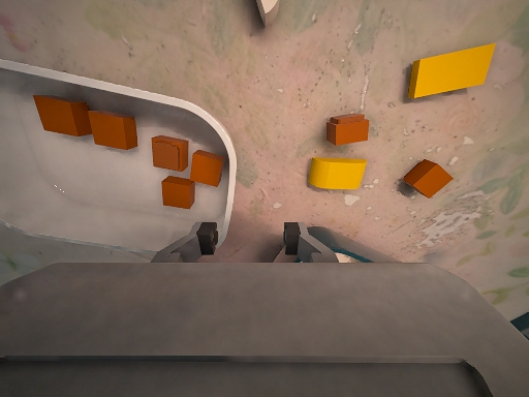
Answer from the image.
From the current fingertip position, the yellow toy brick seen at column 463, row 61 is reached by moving 193 mm right, 117 mm up and 95 mm forward.
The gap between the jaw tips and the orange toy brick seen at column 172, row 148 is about 125 mm.
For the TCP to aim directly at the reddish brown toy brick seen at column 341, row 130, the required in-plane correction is 86 mm right and 59 mm up.
